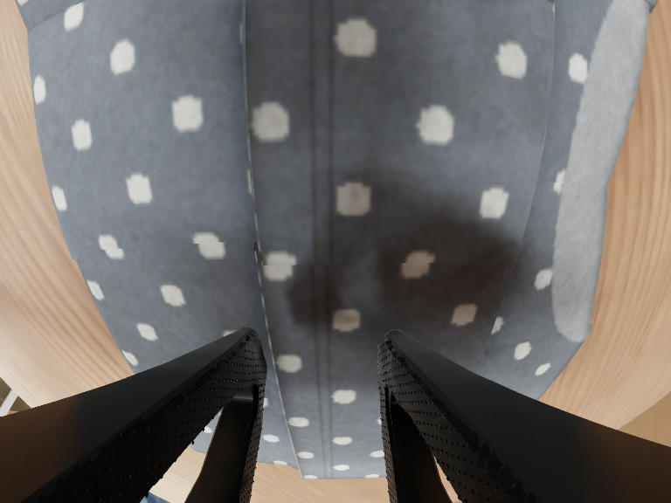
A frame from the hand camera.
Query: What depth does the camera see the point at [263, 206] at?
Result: Its depth is about 7.1cm.
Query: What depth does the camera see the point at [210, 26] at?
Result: Its depth is about 5.3cm.
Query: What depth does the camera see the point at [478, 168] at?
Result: Its depth is about 6.7cm.
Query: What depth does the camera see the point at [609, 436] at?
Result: Its depth is about 1.7cm.
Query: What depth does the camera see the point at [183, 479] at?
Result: Its depth is about 21.4cm.
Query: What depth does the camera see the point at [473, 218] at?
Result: Its depth is about 7.3cm.
